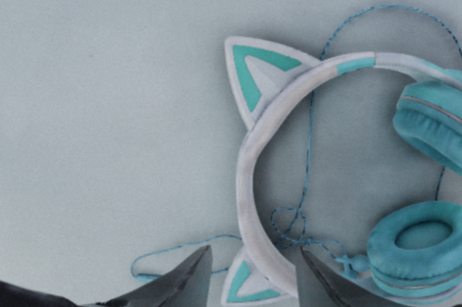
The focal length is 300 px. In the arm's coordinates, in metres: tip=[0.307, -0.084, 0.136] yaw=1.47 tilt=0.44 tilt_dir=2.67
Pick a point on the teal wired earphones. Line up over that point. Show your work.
Teal wired earphones: at (361, 266)
Where the gripper would land: (244, 212)
Offset right in the image ≈ 0.097 m
Offset up in the image ≈ -0.066 m
Image right, in the arm's axes = (cos(yaw), sin(yaw)) = (cos(1.47), sin(1.47)) = (0.101, 0.995)
Image up, in the arm's axes = (-sin(yaw), cos(yaw)) = (-0.995, 0.101)
Move = offset right × image right + offset up × image up = 0.097 × (0.101, 0.995) + (-0.066) × (-0.995, 0.101) = (0.075, 0.090) m
Target = tip + move = (0.307, -0.084) + (0.075, 0.090) = (0.382, 0.006) m
Length of the move = √(0.075² + 0.090²) = 0.117 m
Lined up already (within 0.02 m)? 0.117 ≥ 0.02, so no
